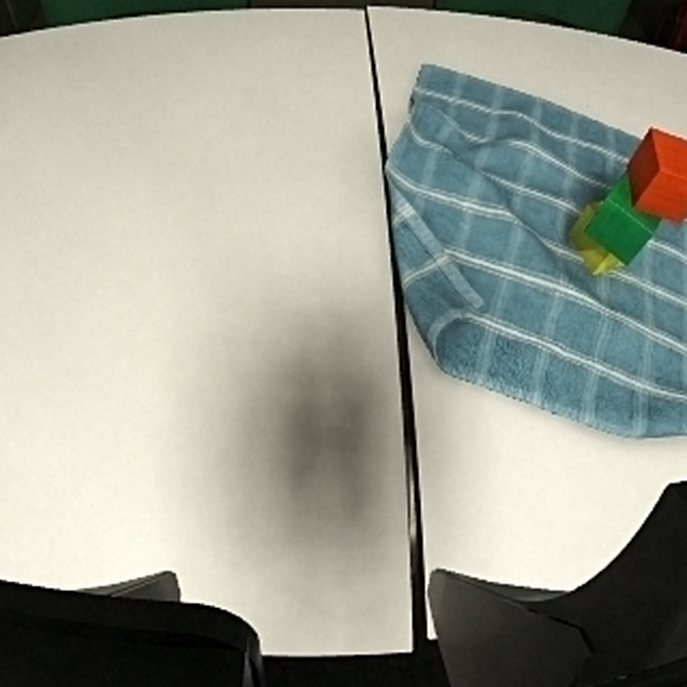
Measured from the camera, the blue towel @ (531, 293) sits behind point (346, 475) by 2.7 inches.
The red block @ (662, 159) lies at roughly 14.2 inches from the camera.
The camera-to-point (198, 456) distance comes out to 15.9 inches.
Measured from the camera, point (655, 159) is 14.3 inches away.
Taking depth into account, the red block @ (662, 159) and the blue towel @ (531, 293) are 6.6 inches apart.
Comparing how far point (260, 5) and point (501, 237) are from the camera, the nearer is point (501, 237).
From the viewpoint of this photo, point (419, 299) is 17.6 inches away.
